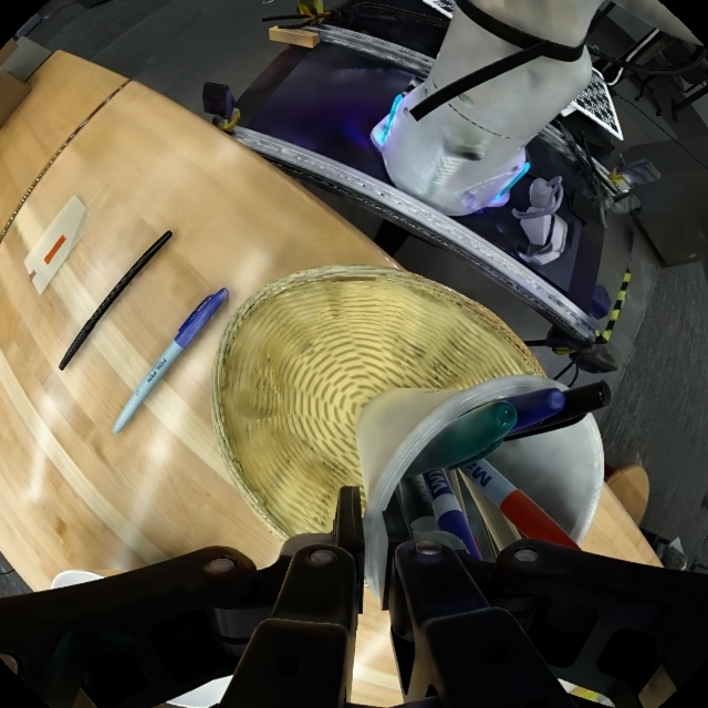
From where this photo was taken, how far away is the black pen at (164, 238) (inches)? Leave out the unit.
8.0

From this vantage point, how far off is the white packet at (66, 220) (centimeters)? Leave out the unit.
19.5

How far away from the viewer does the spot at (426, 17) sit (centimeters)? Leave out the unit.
16.1

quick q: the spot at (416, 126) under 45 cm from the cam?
Yep

